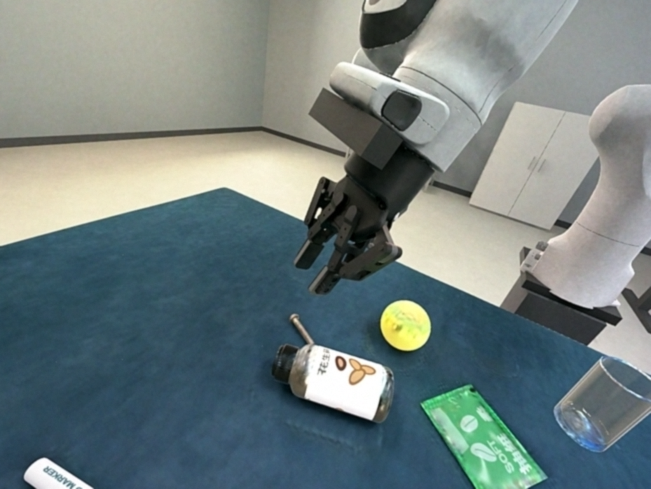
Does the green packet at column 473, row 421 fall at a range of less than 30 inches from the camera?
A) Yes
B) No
A
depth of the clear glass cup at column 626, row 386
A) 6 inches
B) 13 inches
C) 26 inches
B
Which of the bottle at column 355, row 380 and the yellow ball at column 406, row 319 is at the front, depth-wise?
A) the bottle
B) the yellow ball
A
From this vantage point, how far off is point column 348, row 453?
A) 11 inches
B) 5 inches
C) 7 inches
A
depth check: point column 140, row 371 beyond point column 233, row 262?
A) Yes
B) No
B
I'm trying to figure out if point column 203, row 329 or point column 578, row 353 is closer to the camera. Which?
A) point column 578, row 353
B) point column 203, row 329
B
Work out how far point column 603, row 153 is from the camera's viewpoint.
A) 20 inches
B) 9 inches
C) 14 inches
A
